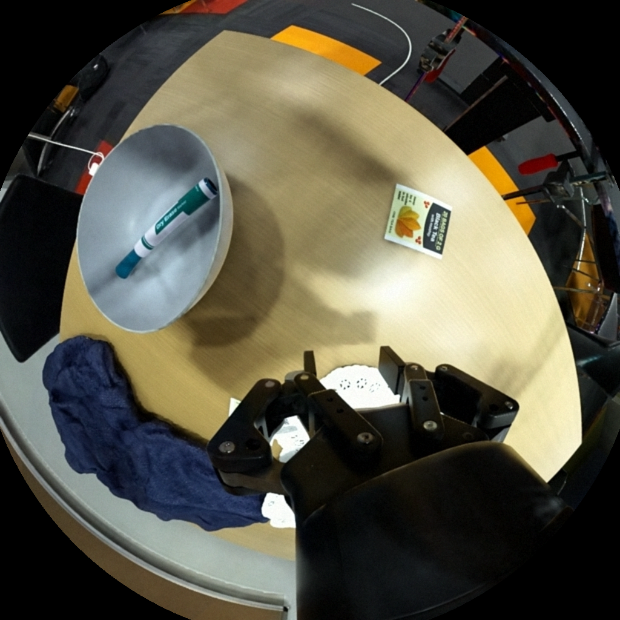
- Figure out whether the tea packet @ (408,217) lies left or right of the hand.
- Aligning the TCP with the tea packet @ (408,217) requires a shift to the right.
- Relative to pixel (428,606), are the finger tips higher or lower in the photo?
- The finger tips are higher in the photo.
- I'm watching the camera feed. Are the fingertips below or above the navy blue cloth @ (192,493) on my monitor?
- In the photo, the fingertips are above the navy blue cloth @ (192,493).
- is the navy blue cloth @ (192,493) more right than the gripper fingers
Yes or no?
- no
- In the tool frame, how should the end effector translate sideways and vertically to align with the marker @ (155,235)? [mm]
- To line the gripper up with the marker @ (155,235) in its own frame, it should move 162 millimeters to the left and 102 millimeters up.
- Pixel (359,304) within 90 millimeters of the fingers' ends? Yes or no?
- yes
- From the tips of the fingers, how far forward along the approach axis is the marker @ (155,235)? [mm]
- In the pointing direction, the distance still to close between the jaws and the marker @ (155,235) is 23 millimeters.
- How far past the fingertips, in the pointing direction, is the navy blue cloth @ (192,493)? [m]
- In the pointing direction, the distance still to close between the jaws and the navy blue cloth @ (192,493) is 0.009 meters.
